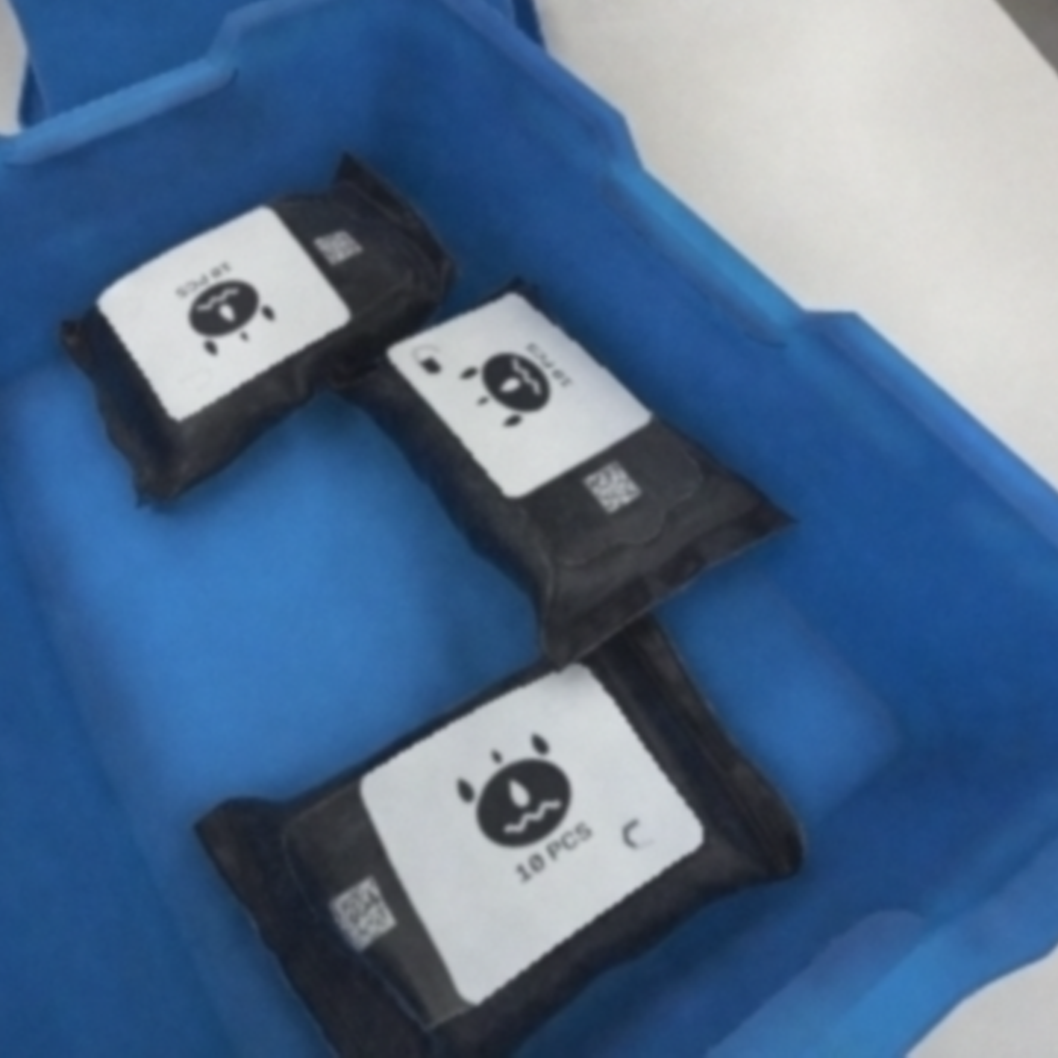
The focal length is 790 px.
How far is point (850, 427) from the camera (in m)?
0.195
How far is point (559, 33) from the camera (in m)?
0.382
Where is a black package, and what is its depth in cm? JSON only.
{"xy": [583, 456], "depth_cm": 22.1}
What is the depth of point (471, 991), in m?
0.163
